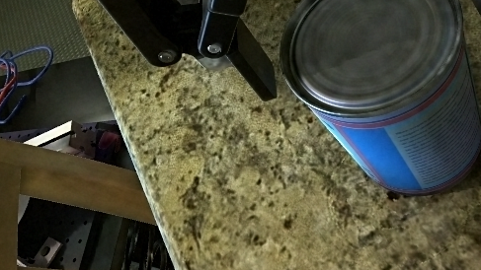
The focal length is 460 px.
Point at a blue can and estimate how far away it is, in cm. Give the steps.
Location: (407, 79)
Edge pixels: (297, 96), (470, 65)
Size in the image = √((470 − 297)² + (96 − 65)²) = 176 px
Real size ≈ 6.9 cm
Distance from the camera = focal length × real size / size in the image = 460 × 6.9 / 176 = 18.0 cm
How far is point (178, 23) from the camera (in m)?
0.175
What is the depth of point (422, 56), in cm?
17.2
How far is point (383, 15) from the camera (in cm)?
19.0
